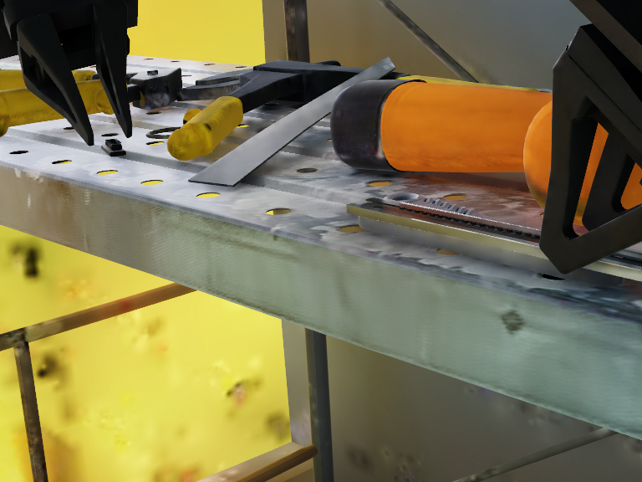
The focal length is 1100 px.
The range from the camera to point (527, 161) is 0.455 m.
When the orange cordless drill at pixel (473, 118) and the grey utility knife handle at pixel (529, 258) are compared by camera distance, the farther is the orange cordless drill.
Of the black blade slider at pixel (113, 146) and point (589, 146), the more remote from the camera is the black blade slider at pixel (113, 146).
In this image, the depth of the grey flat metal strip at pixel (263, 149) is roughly 0.614 m.
